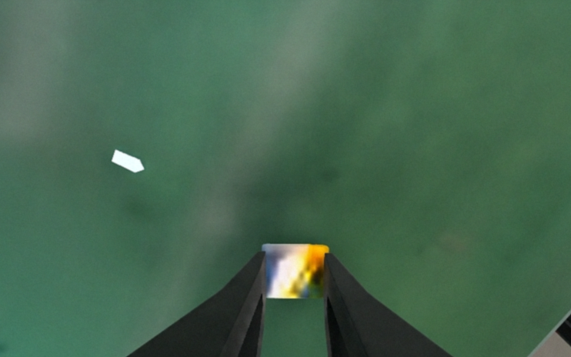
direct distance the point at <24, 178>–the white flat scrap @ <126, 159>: 4.7cm.
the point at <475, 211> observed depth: 13.6cm.
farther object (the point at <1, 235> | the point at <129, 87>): The point at <1, 235>.
